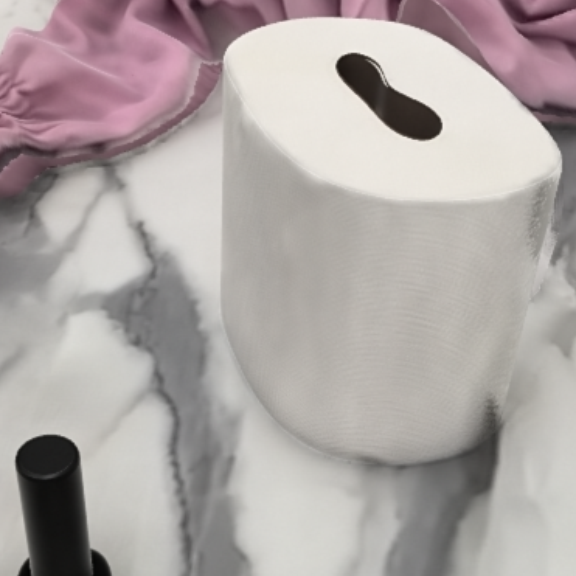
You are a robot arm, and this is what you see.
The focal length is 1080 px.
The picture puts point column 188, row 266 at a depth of 46.5 centimetres.
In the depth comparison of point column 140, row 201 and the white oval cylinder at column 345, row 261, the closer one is the white oval cylinder at column 345, row 261.
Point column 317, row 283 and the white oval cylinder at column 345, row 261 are 1.5 centimetres apart.
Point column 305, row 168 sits 32.1 centimetres from the camera.
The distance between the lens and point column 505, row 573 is 34.0 centimetres.
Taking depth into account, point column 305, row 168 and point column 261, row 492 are 11.2 centimetres apart.
